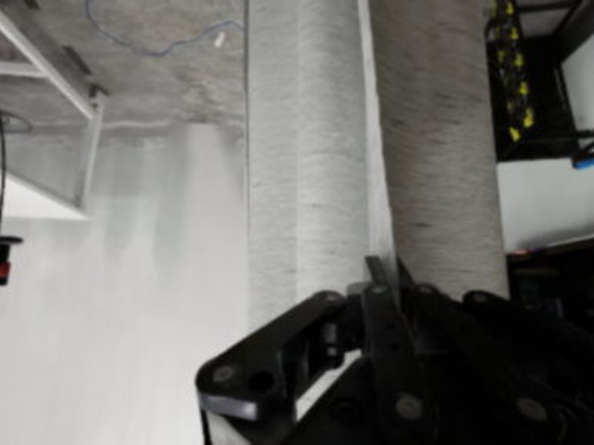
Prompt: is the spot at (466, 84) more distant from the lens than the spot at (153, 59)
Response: no

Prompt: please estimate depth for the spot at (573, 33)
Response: Roughly 1300 mm.

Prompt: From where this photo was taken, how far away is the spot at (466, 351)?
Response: That's 78 mm.

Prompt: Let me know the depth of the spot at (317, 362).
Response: I'd say 114 mm.

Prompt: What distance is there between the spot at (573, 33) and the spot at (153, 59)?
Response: Around 2037 mm.

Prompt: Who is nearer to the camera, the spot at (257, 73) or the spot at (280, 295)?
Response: Looks like the spot at (280, 295).

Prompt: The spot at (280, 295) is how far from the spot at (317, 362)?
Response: I get 266 mm.

